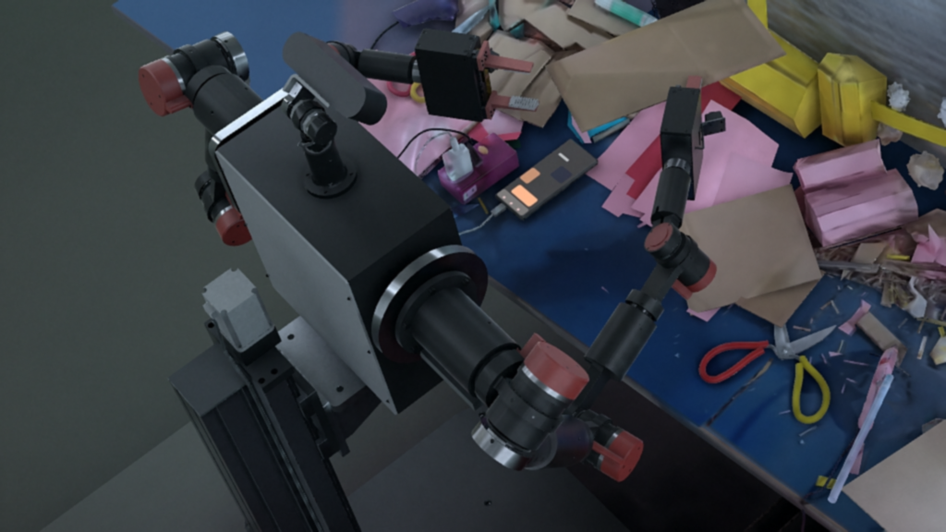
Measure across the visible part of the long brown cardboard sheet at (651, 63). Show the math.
True span ~ 32.1 cm
Edge pixels: (562, 98), (761, 22)
Apparent span = sqrt((761 - 562)**2 + (98 - 22)**2) = 213 px
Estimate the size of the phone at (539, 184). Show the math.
True span ~ 16.1 cm
Edge pixels: (507, 208), (585, 150)
Apparent span = sqrt((585 - 507)**2 + (208 - 150)**2) = 97 px
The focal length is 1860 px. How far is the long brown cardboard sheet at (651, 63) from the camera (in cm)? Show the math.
Depth = focal length * true span / apparent span = 1860 * 32.1 / 213 = 280.3 cm
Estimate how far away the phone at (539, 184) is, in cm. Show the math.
Depth = focal length * true span / apparent span = 1860 * 16.1 / 97 = 308.7 cm
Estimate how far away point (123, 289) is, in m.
4.043
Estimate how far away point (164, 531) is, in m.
3.658
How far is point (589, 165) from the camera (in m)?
2.936
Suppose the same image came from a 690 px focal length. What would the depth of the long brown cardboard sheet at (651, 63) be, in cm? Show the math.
Depth = focal length * true span / apparent span = 690 * 32.1 / 213 = 104.0 cm
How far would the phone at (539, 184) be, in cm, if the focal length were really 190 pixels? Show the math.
Depth = focal length * true span / apparent span = 190 * 16.1 / 97 = 31.5 cm
